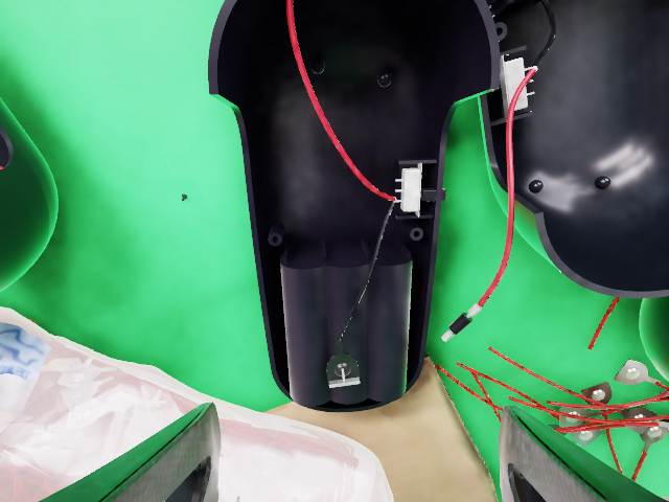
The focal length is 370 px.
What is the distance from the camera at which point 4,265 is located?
0.11 m

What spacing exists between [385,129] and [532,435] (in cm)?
9.4

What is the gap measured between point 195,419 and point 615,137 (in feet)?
0.48

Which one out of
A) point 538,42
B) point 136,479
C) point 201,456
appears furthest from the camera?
point 538,42

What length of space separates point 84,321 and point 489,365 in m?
0.17

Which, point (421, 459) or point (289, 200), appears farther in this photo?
point (421, 459)

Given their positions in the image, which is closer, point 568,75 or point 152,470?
point 152,470

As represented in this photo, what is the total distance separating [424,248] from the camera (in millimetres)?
125

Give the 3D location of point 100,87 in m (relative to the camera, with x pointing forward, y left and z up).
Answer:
(0.127, 0.079, 0.056)

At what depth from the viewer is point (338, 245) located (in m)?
0.13

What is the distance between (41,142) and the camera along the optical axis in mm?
135

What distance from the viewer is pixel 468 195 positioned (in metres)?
0.13

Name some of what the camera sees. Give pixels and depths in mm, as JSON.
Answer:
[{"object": "black holder", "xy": [340, 164], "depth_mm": 129}]

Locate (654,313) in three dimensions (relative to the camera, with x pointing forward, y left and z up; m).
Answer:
(0.115, -0.099, -0.019)

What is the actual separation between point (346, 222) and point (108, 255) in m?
0.10

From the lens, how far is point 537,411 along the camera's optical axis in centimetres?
16.2

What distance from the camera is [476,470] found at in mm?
171

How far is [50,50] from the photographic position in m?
0.12
